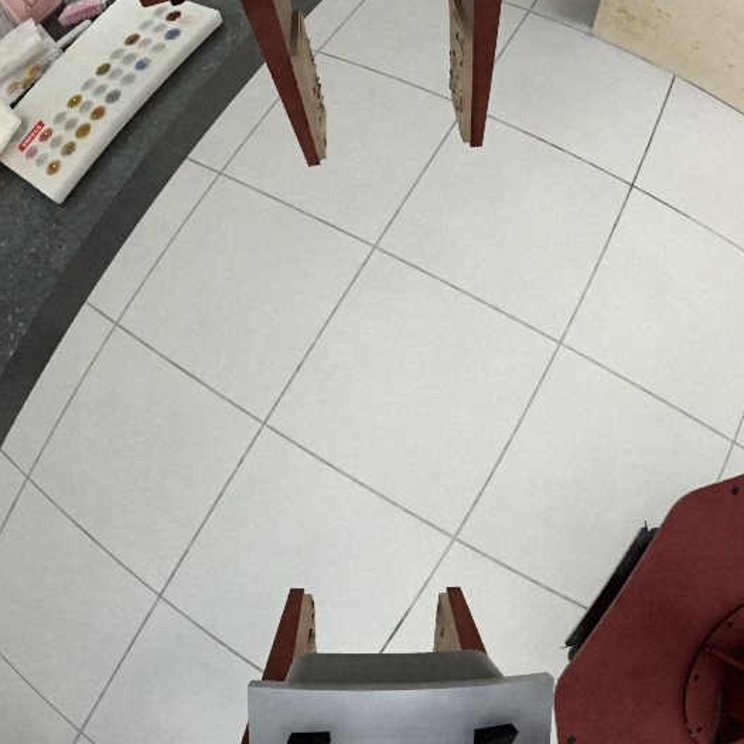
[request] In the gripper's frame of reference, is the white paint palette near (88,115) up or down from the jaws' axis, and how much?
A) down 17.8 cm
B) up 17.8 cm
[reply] B)
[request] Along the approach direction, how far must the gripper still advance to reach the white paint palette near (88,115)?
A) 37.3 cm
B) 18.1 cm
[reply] B)
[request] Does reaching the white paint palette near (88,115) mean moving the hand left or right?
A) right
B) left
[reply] B)
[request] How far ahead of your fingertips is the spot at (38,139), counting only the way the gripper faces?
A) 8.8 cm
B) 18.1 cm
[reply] B)
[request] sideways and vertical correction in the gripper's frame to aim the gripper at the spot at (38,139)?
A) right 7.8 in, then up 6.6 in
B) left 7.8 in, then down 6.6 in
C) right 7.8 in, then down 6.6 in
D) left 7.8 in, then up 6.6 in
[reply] D)
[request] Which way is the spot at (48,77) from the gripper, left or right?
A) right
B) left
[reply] B)
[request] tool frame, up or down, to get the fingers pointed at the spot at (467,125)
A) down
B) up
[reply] B)
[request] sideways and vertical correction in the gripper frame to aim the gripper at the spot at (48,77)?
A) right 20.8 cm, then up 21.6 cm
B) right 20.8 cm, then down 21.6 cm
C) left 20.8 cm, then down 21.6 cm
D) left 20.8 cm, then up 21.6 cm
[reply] D)
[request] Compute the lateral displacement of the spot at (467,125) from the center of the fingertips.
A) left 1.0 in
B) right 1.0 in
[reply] B)
